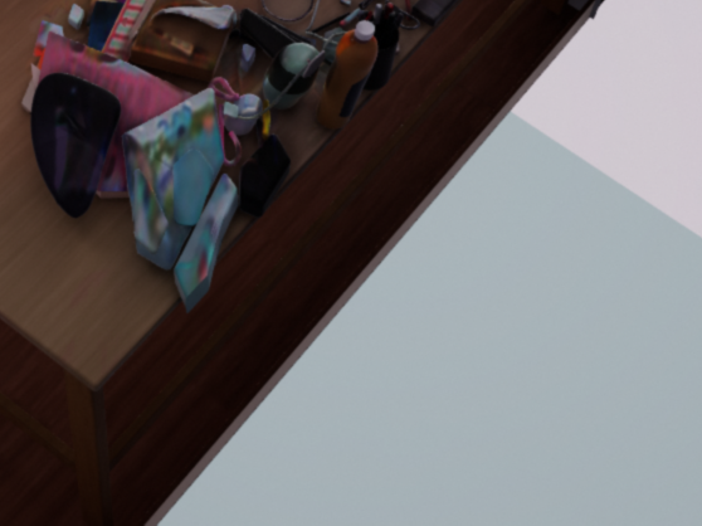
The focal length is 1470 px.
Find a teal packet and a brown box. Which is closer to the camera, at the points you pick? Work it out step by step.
Teal packet: at (191, 290), depth ≈ 199.9 cm
Brown box: at (179, 28), depth ≈ 223.0 cm
Comparison: 199.9 < 223.0
Closer to the camera: teal packet
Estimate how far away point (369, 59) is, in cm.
209.4
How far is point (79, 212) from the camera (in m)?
2.039
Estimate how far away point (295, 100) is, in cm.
220.6
